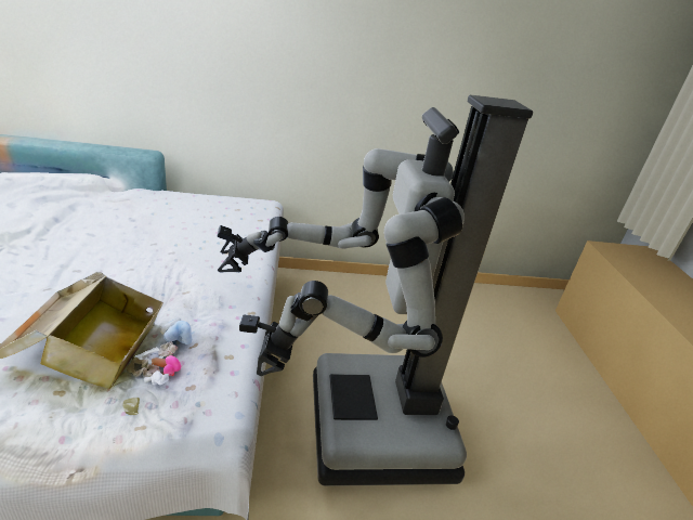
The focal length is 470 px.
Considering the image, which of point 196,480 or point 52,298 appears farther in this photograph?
point 52,298

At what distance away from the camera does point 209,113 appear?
215.2 cm

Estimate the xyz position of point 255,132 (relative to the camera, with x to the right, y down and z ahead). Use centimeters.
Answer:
(-43.5, -60.4, 221.1)

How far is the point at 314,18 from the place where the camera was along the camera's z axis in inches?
77.63

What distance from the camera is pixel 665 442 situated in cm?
179.2

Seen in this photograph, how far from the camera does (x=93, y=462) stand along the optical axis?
1.05 meters

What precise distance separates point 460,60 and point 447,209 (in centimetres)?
132.6

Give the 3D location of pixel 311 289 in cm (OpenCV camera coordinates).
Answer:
(-7.9, 6.7, 104.7)

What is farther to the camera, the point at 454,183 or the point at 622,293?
the point at 622,293

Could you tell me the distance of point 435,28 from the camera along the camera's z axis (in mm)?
2019

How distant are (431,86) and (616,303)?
1.30m

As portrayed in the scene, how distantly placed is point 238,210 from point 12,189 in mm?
916

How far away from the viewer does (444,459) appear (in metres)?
1.48

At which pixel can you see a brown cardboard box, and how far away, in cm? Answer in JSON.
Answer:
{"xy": [100, 335], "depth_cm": 132.7}

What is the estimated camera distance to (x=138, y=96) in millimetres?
2096

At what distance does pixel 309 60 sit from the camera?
2.06 meters

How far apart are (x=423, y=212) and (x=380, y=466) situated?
85.4 centimetres
